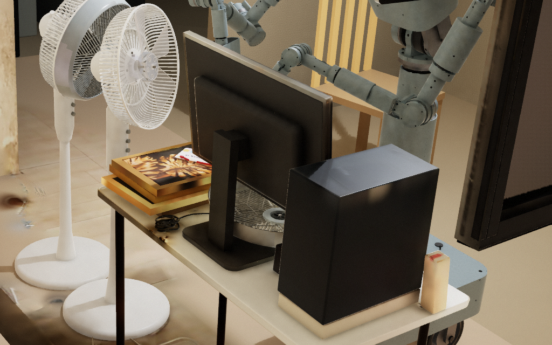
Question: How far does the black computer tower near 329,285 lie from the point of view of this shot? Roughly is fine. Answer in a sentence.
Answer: The camera sees the black computer tower near 329,285 at a depth of 7 feet.

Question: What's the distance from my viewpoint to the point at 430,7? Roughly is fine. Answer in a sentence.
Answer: The depth of the point at 430,7 is 9 feet.

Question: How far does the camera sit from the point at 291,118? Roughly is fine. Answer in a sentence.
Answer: The distance between the lens and the point at 291,118 is 7 feet.

